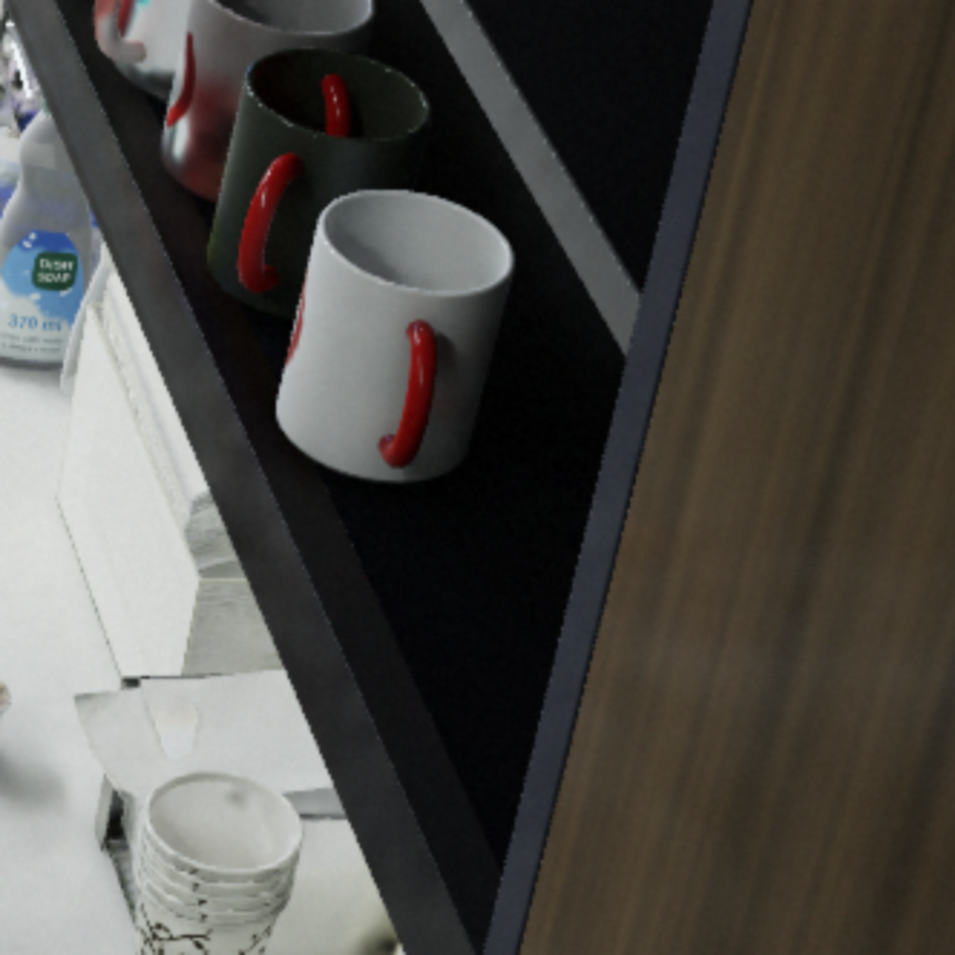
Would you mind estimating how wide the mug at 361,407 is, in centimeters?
8

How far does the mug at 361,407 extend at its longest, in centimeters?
12

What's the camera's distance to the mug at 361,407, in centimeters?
183

